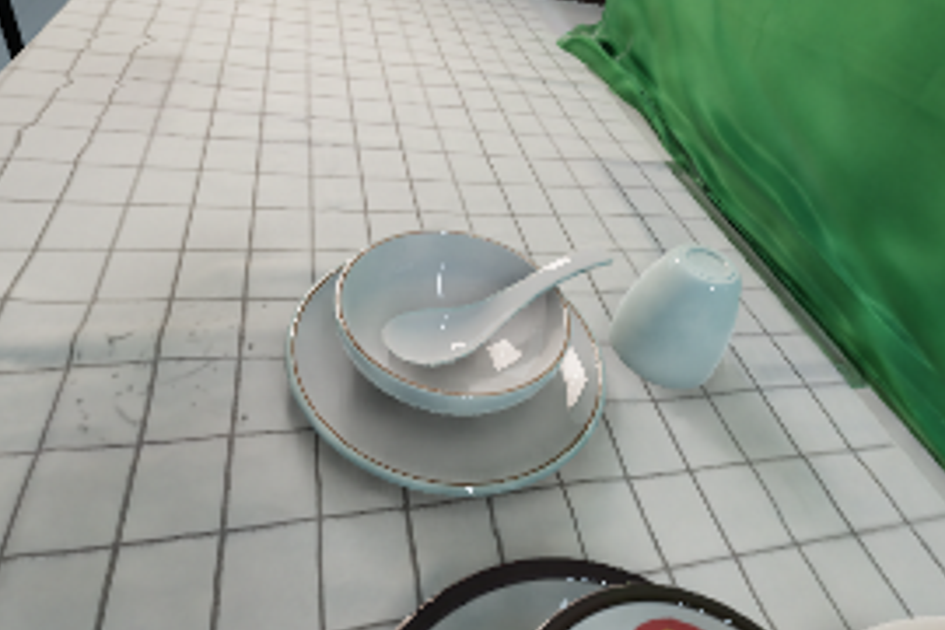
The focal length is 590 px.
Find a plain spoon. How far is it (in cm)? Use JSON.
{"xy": [442, 334], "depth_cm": 33.6}
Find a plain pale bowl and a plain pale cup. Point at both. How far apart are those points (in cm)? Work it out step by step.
Plain pale bowl: at (463, 274), depth ≈ 36.4 cm
Plain pale cup: at (666, 313), depth ≈ 34.4 cm
Difference across the image ≈ 12.2 cm
Depth difference = 36.4 - 34.4 = 2.0 cm
Total distance = sqrt(difference across the image^2 + depth difference^2) = sqrt(12.2^2 + 2.0^2) = 12.4 cm
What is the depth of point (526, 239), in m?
0.46
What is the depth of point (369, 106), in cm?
57.0
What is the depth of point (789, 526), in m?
0.31
